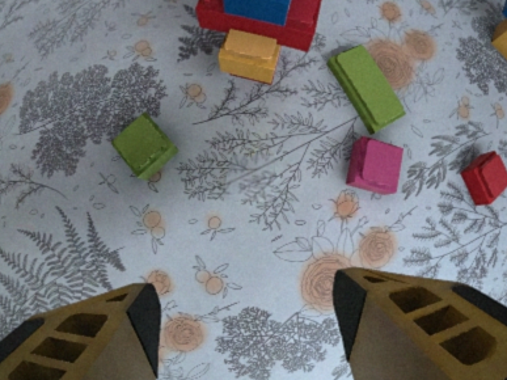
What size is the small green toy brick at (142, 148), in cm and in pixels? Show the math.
Physical span ≈ 3.2 cm
Endpoints: (126, 163), (162, 131)
Span in pixels = sqrt((162 - 126)^2 + (163 - 131)^2) = 48 px
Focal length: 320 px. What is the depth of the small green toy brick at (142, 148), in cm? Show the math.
Distance = focal length * physical span / span in pixels = 320 * 3.2 / 48 = 21.3 cm
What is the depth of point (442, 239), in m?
0.21
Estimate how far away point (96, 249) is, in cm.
21.1
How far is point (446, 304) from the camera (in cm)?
5.8
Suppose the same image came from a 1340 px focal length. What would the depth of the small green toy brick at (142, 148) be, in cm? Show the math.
Distance = focal length * physical span / span in pixels = 1340 * 3.2 / 48 = 89.3 cm
